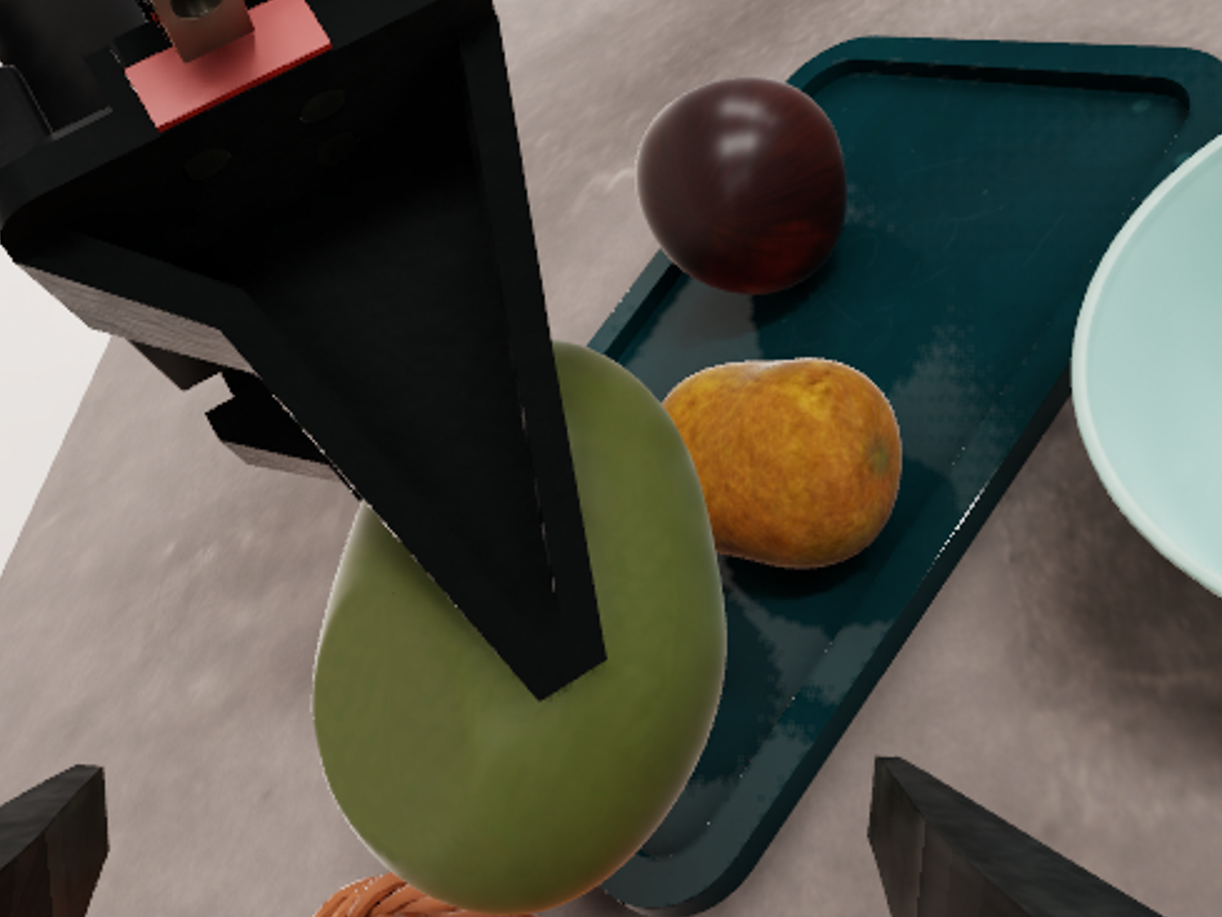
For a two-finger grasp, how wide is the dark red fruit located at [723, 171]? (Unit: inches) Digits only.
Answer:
2.5
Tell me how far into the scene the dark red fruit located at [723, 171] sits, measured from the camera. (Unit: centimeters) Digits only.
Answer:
31.7
